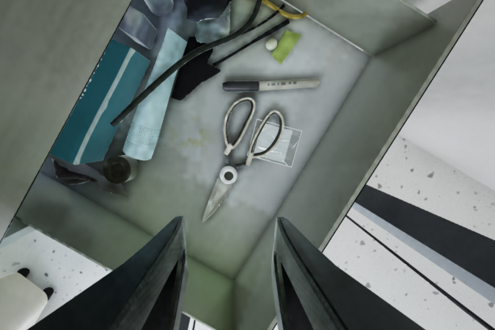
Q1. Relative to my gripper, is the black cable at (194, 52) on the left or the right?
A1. Left

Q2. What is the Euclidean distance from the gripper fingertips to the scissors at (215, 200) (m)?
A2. 0.236 metres

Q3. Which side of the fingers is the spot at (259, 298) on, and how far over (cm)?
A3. Right by 3.0 centimetres

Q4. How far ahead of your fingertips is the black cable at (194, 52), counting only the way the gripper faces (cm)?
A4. 23.1 centimetres

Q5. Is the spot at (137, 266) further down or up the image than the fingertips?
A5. Down

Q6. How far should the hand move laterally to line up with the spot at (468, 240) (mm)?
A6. Right by 249 millimetres

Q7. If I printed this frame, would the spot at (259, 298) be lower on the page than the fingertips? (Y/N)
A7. Y

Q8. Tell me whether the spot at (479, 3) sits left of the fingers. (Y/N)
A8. N

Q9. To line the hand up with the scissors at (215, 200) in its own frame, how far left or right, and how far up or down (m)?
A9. Left by 0.020 metres; down by 0.134 metres

